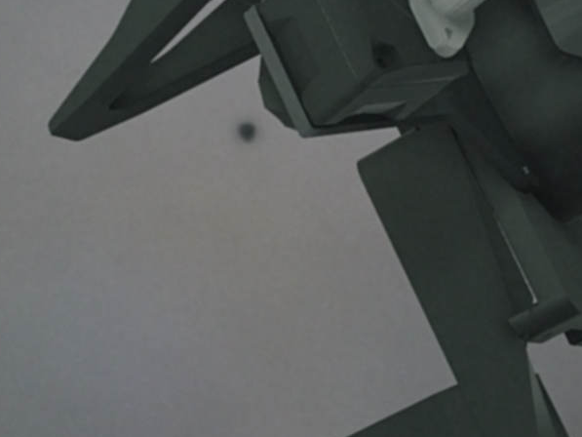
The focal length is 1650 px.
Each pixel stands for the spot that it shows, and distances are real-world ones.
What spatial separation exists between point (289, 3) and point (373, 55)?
0.065 feet

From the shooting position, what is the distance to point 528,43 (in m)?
0.335

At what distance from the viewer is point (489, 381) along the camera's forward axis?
1.078 ft

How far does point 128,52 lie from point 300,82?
111mm

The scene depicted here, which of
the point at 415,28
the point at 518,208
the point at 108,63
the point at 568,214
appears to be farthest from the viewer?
the point at 108,63

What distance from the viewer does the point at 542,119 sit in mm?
335

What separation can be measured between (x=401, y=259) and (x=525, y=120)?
0.038 meters

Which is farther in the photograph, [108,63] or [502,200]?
[108,63]

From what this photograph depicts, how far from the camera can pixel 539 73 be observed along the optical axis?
13.15 inches

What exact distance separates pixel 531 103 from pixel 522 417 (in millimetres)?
63

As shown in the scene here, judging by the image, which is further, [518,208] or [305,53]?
[518,208]

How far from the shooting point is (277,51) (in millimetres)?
280

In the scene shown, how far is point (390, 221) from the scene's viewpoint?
338mm

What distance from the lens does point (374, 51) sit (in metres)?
0.267

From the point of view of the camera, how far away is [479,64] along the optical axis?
33.9 cm

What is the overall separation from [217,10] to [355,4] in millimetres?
149

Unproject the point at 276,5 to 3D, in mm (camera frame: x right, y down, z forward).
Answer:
(-2, -36, 279)

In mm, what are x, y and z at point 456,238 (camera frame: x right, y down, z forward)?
(34, 4, 334)

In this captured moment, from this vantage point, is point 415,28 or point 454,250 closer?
point 415,28

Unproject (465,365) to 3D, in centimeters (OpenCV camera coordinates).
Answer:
(3.5, 2.9, 33.0)

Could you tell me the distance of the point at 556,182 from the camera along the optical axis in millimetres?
342

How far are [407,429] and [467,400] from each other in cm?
1.6

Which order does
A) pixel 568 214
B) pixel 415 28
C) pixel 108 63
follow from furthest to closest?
pixel 108 63
pixel 568 214
pixel 415 28
